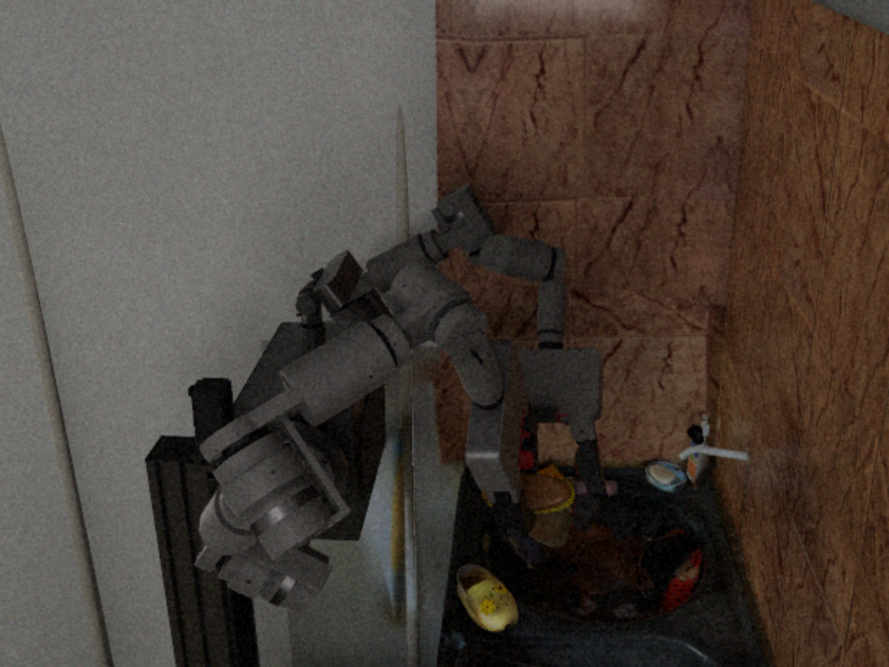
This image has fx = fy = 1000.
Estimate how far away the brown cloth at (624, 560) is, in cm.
214.5
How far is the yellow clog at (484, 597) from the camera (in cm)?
182.2
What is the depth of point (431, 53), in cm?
195.2
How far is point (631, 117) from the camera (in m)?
1.995
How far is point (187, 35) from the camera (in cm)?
194.4
